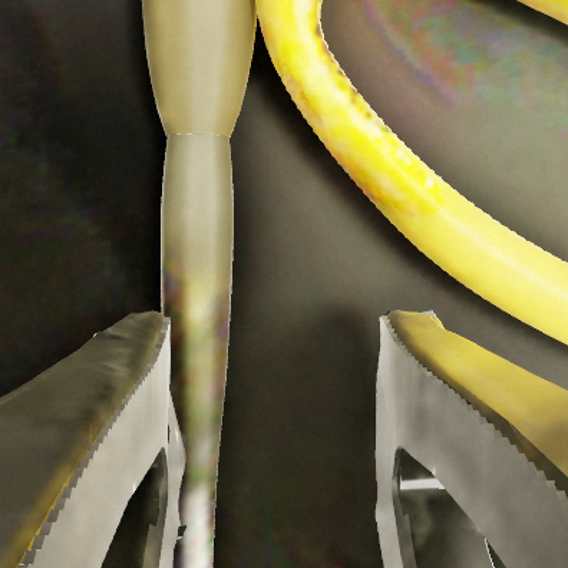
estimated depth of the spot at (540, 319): 0.089 m
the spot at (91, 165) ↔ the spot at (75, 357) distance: 0.036 m
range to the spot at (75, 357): 0.066 m
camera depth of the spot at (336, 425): 0.098 m
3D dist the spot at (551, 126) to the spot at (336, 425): 0.041 m
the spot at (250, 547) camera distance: 0.097 m
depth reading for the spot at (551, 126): 0.099 m
